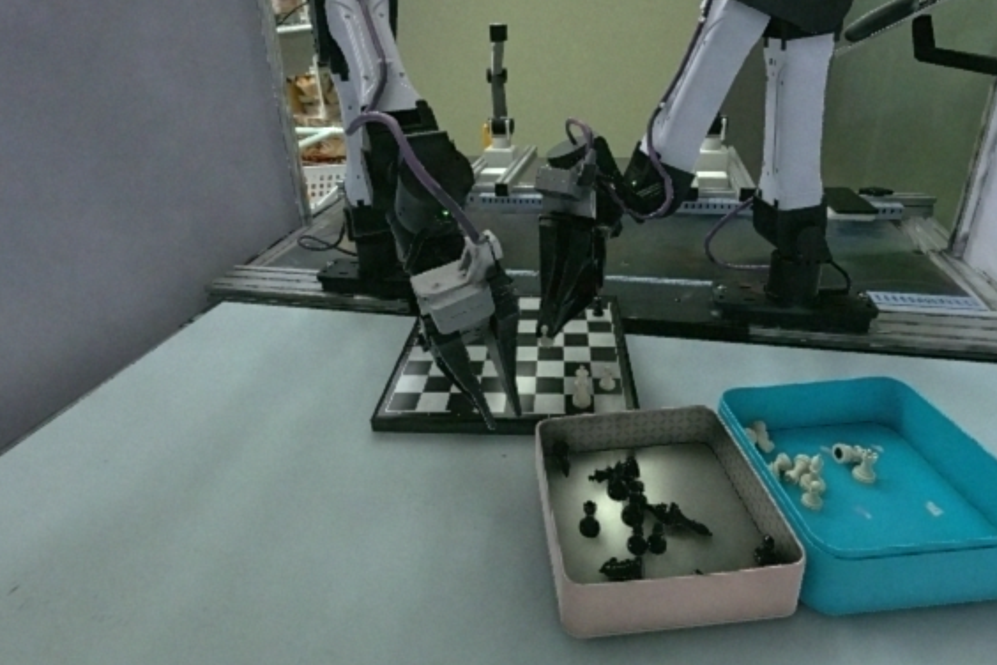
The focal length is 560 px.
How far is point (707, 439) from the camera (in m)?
0.548
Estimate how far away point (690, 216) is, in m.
1.164
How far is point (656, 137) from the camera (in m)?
0.653
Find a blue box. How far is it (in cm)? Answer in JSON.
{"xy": [860, 554], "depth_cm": 37.9}
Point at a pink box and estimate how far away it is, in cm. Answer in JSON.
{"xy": [713, 462], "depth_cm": 53.0}
